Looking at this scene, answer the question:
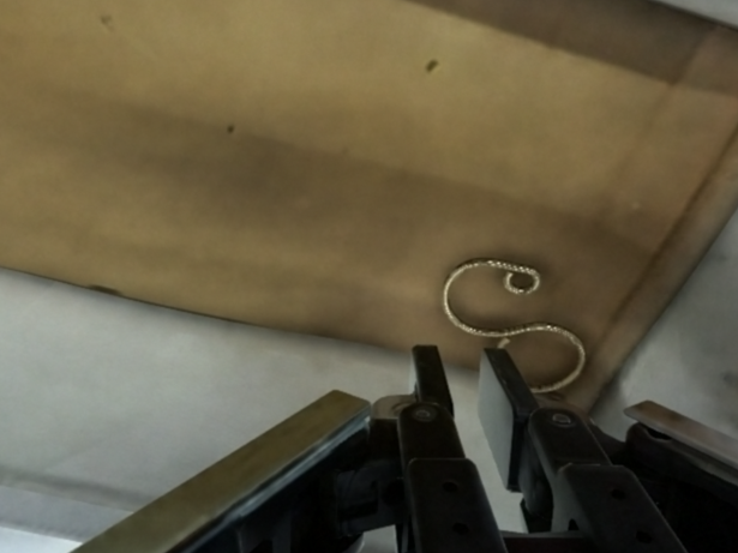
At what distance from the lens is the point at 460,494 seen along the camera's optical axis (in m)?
0.091

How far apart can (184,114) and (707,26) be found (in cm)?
15.8

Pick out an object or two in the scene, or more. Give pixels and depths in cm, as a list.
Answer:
- metal wire hook [545, 386]: 23.7 cm

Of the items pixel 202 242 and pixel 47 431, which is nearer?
pixel 47 431

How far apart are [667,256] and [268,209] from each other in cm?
14.0

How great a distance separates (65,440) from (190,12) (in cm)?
12.5

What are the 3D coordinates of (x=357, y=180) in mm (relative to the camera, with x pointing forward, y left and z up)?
(190, 4, 33)

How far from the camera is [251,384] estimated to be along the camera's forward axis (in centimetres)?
19.8

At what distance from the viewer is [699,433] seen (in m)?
0.110

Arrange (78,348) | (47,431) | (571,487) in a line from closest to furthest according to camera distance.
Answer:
(571,487)
(47,431)
(78,348)

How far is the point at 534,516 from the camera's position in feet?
0.414

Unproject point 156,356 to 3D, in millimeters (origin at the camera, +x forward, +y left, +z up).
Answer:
(197, 72, -27)

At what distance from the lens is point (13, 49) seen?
0.549 feet

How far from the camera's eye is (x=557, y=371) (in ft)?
0.775

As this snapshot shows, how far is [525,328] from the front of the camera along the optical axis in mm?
221

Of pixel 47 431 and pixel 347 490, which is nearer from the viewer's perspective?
pixel 347 490

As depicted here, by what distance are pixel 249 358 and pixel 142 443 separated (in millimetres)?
53

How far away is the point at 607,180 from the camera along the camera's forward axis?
185 mm
